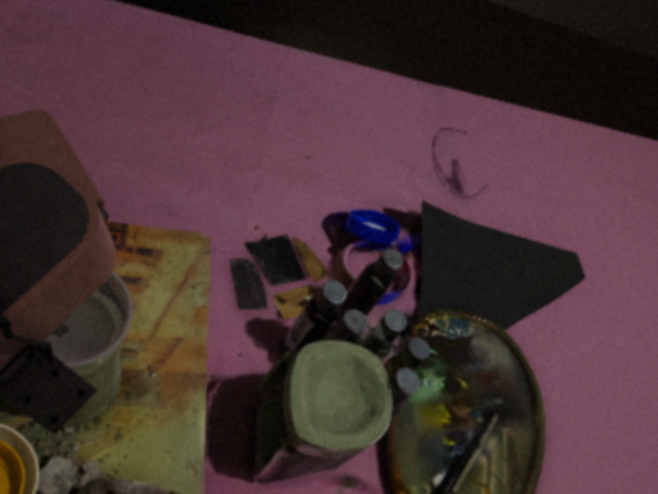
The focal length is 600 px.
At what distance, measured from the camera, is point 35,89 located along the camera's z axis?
0.632m

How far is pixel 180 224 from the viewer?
588 mm

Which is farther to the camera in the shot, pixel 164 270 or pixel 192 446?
pixel 164 270

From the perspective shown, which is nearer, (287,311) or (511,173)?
(287,311)

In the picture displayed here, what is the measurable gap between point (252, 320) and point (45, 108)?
0.308 meters

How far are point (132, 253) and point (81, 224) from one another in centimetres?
32.5

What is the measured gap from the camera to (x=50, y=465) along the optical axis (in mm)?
411

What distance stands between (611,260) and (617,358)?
16.0 centimetres

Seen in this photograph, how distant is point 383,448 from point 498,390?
0.140 meters

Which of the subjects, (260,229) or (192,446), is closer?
(192,446)

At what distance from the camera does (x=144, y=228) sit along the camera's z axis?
0.571 m

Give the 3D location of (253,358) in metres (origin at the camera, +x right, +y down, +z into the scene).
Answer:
(-0.065, 0.097, 0.527)

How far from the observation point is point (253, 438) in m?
0.478

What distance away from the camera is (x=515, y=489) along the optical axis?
0.521 m

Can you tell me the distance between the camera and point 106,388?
1.430 ft

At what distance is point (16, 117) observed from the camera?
45.0 cm

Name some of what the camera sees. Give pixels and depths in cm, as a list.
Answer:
- grey-green squarish container (296,435): 40.7 cm

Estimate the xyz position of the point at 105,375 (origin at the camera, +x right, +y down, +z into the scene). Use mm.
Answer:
(-153, 88, 418)
